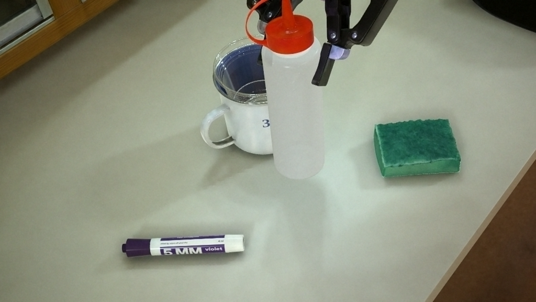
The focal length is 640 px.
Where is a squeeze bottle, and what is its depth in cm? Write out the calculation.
Location: (294, 127)
Edges: (268, 112), (322, 106)
Apparent size = sqrt((322 - 268)^2 + (112 - 106)^2) = 54 px
Physical size: about 5.1 cm
Distance from the camera = focal length * physical size / apparent size = 640 * 5.1 / 54 = 60.4 cm
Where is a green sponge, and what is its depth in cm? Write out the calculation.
Location: (400, 146)
Edges: (374, 149), (456, 144)
Apparent size = sqrt((456 - 374)^2 + (149 - 144)^2) = 82 px
Physical size: about 8.6 cm
Distance from the camera = focal length * physical size / apparent size = 640 * 8.6 / 82 = 67.1 cm
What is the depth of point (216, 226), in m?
0.66
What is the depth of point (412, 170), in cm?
67.8
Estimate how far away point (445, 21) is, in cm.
85.2
